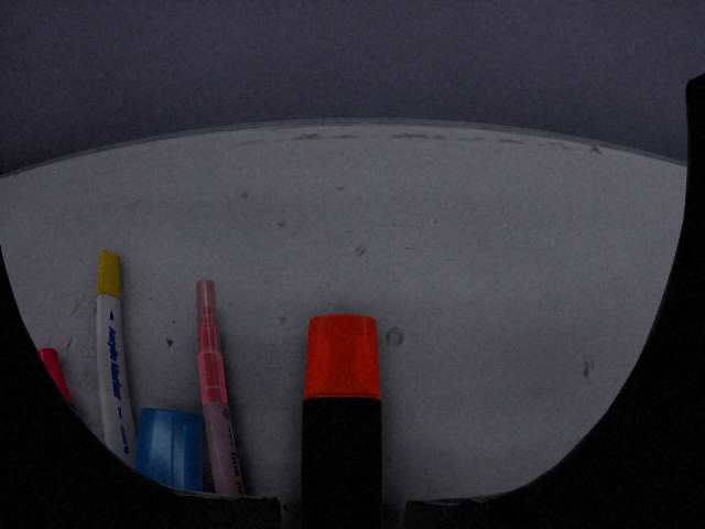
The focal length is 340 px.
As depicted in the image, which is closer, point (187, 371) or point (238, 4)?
point (187, 371)

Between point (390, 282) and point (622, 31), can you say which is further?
point (622, 31)

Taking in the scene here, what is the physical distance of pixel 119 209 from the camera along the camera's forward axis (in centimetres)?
18.7

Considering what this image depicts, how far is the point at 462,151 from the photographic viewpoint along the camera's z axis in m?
0.213

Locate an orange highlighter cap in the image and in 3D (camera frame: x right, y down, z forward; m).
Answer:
[357, 364], at (0.002, 0.034, 0.114)

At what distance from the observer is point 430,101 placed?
258 mm

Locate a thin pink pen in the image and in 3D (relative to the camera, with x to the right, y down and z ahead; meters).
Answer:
[219, 430], at (-0.047, 0.058, 0.105)

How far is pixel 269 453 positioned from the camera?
110 millimetres

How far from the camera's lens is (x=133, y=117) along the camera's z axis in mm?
255

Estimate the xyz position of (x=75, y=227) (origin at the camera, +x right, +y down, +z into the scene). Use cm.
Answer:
(-18.9, -2.5, 18.0)

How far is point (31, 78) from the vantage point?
19.5 centimetres

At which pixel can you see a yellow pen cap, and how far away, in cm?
[108, 280], 14.3 cm

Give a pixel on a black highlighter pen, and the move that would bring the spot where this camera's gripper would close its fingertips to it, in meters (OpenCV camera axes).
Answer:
(338, 440), offset (-0.001, -0.013, 0.014)

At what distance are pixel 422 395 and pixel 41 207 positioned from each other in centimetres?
30.5

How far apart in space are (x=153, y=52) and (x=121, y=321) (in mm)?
216

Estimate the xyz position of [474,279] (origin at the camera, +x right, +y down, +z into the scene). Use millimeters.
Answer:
(57, 7, 154)

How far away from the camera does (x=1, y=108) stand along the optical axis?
207 mm

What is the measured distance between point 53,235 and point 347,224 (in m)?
0.208

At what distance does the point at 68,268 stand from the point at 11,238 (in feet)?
0.342

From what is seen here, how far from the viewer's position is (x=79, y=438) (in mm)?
22

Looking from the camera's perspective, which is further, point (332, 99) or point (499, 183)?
point (332, 99)
